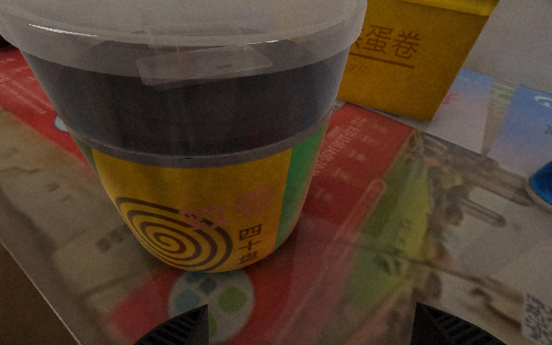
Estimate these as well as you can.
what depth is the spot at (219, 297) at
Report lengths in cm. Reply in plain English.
Looks like 15 centimeters.
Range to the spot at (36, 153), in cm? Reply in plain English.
Estimated at 22 centimeters.
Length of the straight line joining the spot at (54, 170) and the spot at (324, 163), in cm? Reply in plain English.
Just about 21 centimeters.
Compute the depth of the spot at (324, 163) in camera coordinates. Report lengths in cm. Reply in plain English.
Approximately 24 centimeters.
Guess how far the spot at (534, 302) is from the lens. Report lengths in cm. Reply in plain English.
Depth: 17 centimeters.
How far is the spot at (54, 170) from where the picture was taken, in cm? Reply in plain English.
21 centimeters or so.
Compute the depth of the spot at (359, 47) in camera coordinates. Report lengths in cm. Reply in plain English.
Looks like 27 centimeters.
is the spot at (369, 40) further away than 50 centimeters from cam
No.
